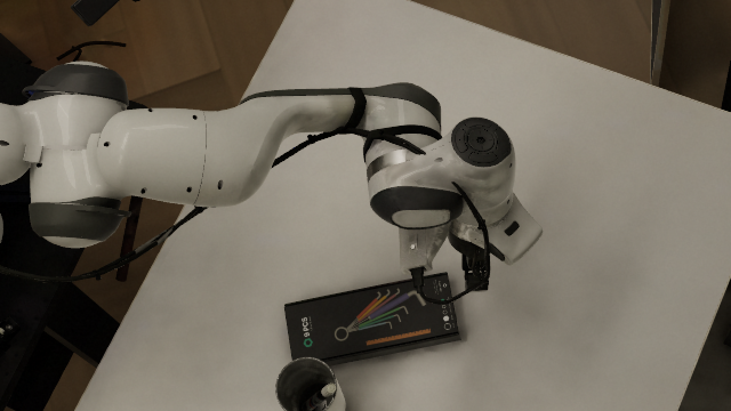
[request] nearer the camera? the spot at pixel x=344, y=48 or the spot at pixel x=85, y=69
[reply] The spot at pixel x=85, y=69
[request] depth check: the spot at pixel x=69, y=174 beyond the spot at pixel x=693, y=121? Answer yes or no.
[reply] No
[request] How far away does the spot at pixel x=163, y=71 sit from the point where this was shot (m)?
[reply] 2.9 m
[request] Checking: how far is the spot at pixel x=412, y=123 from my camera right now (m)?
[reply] 1.5 m
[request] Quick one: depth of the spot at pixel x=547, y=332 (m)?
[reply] 1.8 m
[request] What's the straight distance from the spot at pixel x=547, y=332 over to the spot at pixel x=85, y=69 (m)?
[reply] 0.8 m
